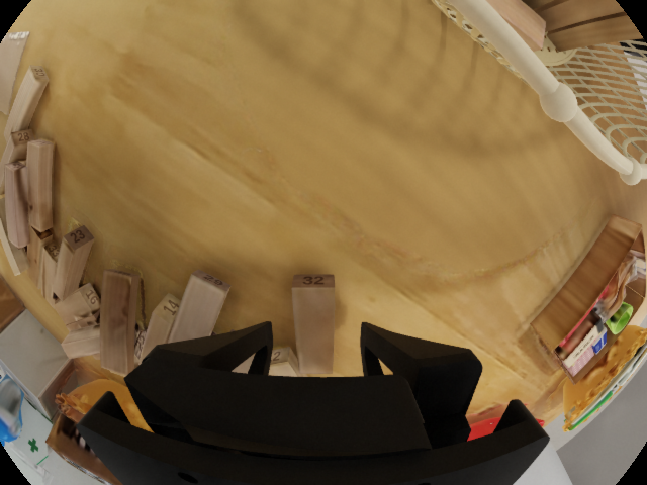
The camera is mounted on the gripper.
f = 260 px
**Which is further into the scene, the cream basket near (494, 32) or the spot at (594, 275)? Reply in plain English.**
That's the spot at (594, 275).

**depth from camera for the spot at (399, 414)
Reply in plain English.**
Around 0.041 meters.

**what is distance between the cream basket near (494, 32) and the spot at (594, 275)
Reply in plain English.**
Around 0.207 meters, point to point.

